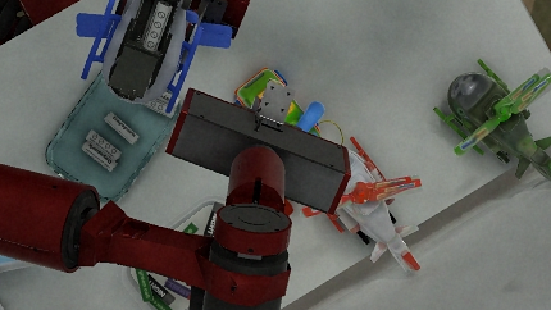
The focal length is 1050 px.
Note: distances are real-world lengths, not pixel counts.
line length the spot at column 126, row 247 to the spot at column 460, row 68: 74.5 cm
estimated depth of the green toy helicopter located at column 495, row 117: 132.2 cm
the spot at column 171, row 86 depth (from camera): 102.0 cm
